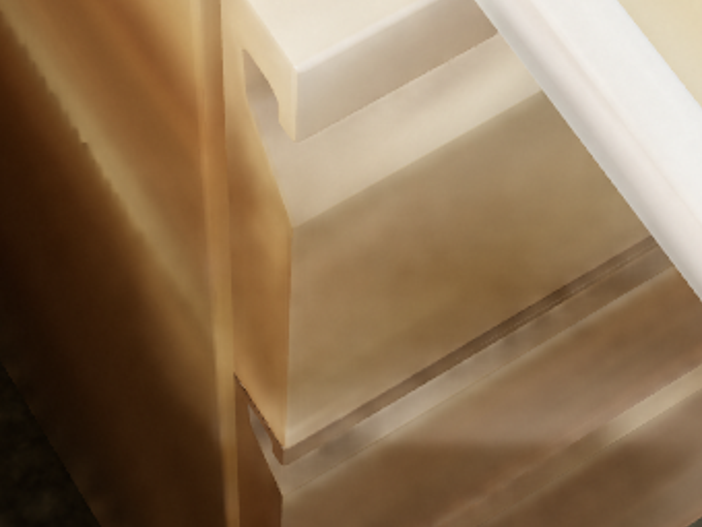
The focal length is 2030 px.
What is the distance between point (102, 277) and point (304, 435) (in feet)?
0.319

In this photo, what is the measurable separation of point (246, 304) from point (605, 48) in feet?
0.454

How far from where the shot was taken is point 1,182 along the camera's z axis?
54.4 centimetres

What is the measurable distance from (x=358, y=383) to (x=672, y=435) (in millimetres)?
275

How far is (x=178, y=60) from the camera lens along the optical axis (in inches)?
11.45

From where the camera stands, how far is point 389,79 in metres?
0.269

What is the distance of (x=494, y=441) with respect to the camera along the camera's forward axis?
0.492 m

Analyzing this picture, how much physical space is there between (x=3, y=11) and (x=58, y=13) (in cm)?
5.4

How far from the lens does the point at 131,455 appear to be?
599 millimetres

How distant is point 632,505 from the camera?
0.708 metres

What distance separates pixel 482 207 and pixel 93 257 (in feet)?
0.493

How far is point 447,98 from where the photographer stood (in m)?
0.297

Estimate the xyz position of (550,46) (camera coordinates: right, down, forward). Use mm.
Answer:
(22, -24, 228)

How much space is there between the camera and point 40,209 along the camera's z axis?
0.502 m

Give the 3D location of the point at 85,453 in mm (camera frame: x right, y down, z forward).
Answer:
(-95, 68, 724)

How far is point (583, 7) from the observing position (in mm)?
226

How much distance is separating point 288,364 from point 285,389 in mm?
13

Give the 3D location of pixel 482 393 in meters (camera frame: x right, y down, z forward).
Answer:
(0.029, 0.029, 0.445)
